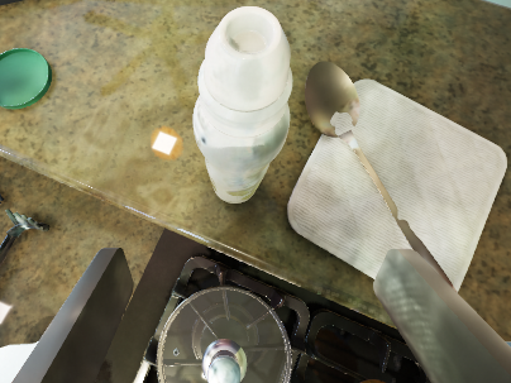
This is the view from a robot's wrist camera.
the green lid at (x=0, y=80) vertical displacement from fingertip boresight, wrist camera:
33 millimeters up
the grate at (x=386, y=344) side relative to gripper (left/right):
right
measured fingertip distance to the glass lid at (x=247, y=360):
304 millimeters
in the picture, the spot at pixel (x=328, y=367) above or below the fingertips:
below
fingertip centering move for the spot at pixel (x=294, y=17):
83 millimeters right / 107 millimeters up
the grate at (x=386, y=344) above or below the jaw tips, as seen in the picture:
below
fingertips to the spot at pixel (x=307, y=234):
180 millimeters
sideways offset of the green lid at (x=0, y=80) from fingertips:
308 millimeters left
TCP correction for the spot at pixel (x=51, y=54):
248 millimeters left / 61 millimeters up
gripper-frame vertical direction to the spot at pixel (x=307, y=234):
down
